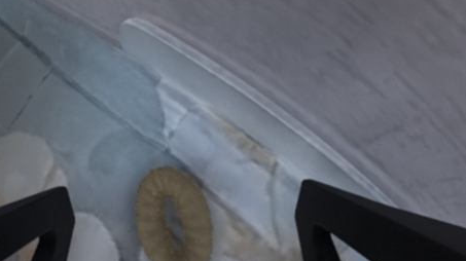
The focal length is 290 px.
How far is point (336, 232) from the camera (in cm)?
6.0
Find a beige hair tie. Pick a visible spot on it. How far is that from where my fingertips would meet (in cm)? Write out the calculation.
Where the fingertips would meet: at (181, 202), depth ≈ 8.7 cm
Beige hair tie: at (155, 249), depth ≈ 10.9 cm
Ahead = object depth - fingertip depth = 10.9 - 8.7 = 2.2 cm
Right of the fingertips ≈ -1.1 cm
Down from the fingertips ≈ 2.1 cm
Total distance = √(ahead² + right² + down²) = √(2.2² + (-1.1)² + 2.1²) = 3.2 cm
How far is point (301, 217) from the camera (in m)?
0.082
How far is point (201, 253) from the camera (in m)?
0.109
